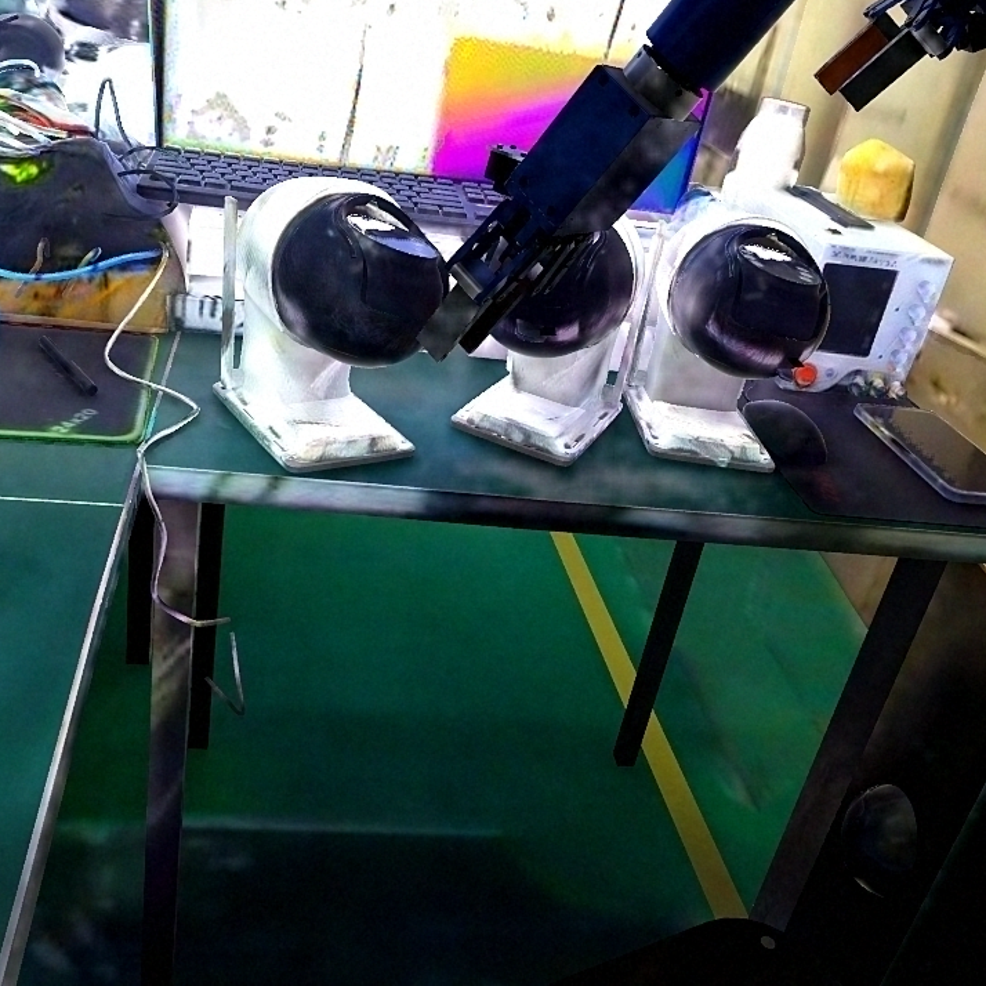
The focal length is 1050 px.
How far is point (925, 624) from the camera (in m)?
1.00
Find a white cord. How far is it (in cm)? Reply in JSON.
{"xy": [163, 261], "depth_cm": 84.9}
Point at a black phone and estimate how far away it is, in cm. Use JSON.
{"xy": [948, 445], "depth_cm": 89.9}
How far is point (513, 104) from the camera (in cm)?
103.8
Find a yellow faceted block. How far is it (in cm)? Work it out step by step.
Location: (881, 192)
Edges: (869, 217), (882, 142)
Span in the image = sqrt((882 - 869)**2 + (217 - 142)**2) = 76 px
Actual span ~ 7.1 cm
Distance from the camera = focal length * actual span / span in the image = 1050 * 7.1 / 76 = 98.1 cm
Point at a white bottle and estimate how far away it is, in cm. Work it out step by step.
Location: (769, 166)
Edges: (737, 143), (800, 164)
Span in the image = sqrt((800 - 737)**2 + (164 - 143)**2) = 66 px
Actual span ~ 7.0 cm
Distance from the camera = focal length * actual span / span in the image = 1050 * 7.0 / 66 = 111.4 cm
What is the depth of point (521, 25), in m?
1.00
